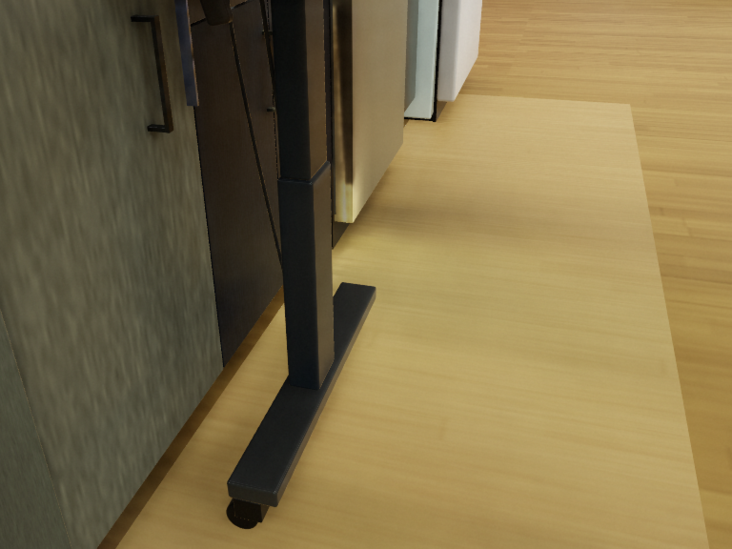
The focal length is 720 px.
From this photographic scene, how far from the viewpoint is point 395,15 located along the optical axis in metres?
1.92

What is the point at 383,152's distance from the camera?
199.8 centimetres

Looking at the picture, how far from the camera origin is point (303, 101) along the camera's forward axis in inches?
36.86

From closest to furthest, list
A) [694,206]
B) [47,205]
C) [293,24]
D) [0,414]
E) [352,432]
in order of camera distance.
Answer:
[0,414]
[47,205]
[293,24]
[352,432]
[694,206]

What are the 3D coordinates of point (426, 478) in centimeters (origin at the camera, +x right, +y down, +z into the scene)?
(9.4, 32.1, 113.3)

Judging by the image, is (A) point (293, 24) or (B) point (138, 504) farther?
(B) point (138, 504)

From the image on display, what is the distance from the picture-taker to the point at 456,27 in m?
2.51

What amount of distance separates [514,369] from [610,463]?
26.8 cm

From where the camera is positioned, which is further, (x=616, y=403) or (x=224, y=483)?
(x=616, y=403)

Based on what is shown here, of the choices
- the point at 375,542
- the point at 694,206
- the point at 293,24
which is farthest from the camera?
the point at 694,206

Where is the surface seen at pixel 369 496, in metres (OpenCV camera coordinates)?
(0.005, 0.339, 1.099)

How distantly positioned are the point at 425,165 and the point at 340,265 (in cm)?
71.4

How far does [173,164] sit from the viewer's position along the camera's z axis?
95.0 centimetres

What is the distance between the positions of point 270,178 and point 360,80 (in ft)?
1.54

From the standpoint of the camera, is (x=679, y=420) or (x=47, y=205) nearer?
(x=47, y=205)

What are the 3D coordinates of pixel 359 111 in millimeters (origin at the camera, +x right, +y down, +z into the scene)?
(-15, -381, 1684)

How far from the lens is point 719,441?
47.95 inches

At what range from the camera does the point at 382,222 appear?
1.95 m

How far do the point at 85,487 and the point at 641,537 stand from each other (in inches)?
30.08

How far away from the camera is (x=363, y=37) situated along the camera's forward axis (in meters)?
1.63

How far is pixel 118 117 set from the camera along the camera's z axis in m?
0.81

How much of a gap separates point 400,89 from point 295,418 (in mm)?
1285

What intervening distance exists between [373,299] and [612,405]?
48.2 cm
